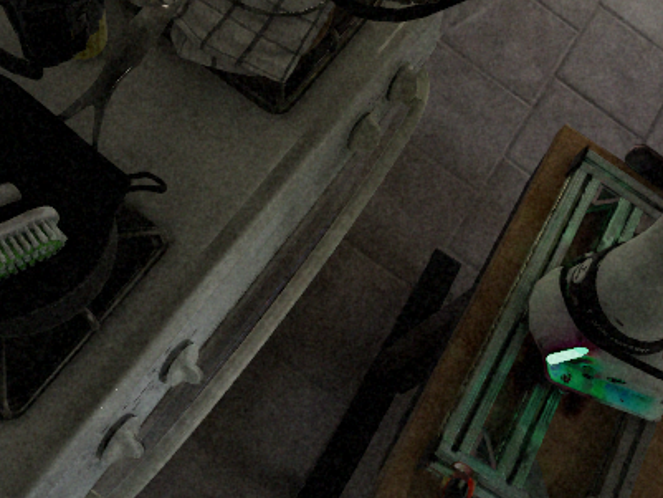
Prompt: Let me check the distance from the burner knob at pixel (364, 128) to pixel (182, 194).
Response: ~0.236 m.

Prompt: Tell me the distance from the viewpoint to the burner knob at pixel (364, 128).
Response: ~0.922 m.

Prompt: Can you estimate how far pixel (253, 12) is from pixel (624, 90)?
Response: ~1.587 m.

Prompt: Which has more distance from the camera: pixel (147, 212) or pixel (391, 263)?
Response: Pixel (391, 263).

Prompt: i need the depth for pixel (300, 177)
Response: ~0.848 m.

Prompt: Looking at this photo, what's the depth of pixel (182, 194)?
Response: ~0.805 m.

